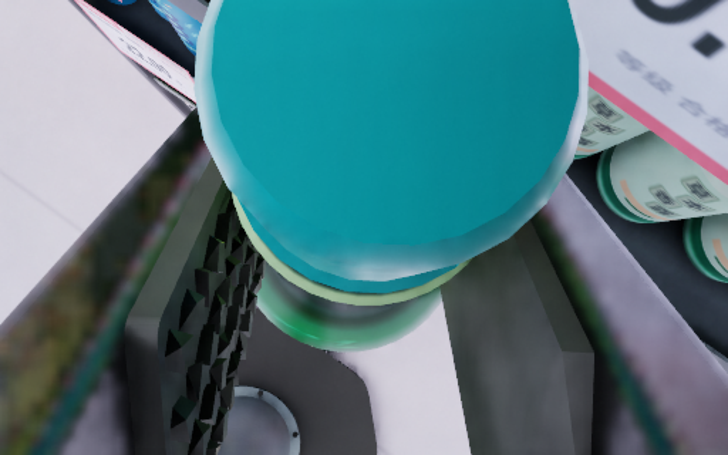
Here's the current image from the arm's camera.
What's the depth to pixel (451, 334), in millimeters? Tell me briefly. Pixel (451, 334) lies at roughly 82 mm from the camera.
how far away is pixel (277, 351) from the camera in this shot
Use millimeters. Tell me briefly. Pixel (277, 351) is at a depth of 1290 mm.
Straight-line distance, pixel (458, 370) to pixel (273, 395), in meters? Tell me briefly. In the real scene, pixel (458, 370) and pixel (273, 395) are separated by 1.246 m, point to point.
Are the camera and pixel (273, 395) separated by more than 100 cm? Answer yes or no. yes
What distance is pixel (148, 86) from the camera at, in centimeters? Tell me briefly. The camera sees pixel (148, 86) at a depth of 133.5 cm.
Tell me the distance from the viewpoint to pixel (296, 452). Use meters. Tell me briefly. Pixel (296, 452) has a depth from the camera of 1.269 m.
